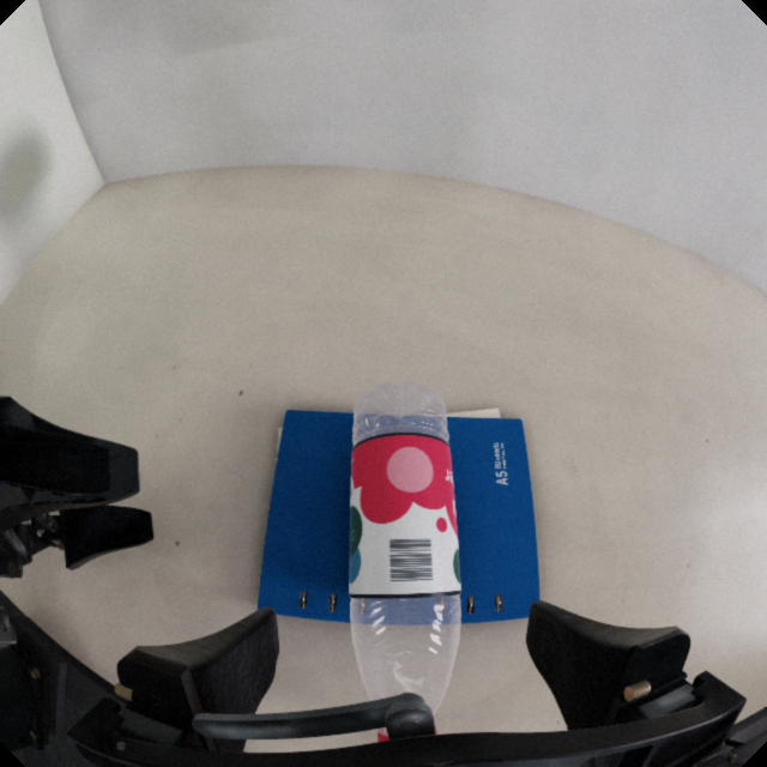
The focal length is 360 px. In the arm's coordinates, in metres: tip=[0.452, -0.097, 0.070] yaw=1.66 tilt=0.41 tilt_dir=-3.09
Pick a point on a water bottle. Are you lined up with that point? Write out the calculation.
Water bottle: at (409, 568)
Going straight down, the gripper lands at: (401, 625)
Gap right in the image ≈ 0.004 m
Gap up in the image ≈ 0.029 m
Image right, in the arm's axes = (cos(yaw), sin(yaw)) = (cos(1.66), sin(1.66)) = (-0.089, 0.996)
Image up, in the arm's axes = (-sin(yaw), cos(yaw)) = (-0.996, -0.089)
Move = gap right × image right + gap up × image up = 0.004 × (-0.089, 0.996) + 0.029 × (-0.996, -0.089) = (-0.029, 0.001) m
New position = tip + move = (0.452, -0.097) + (-0.029, 0.001) = (0.423, -0.096) m
Length of the move = √((-0.029)² + 0.001²) = 0.029 m
Lined up (within 0.02 m)? 0.029 ≥ 0.02, so no
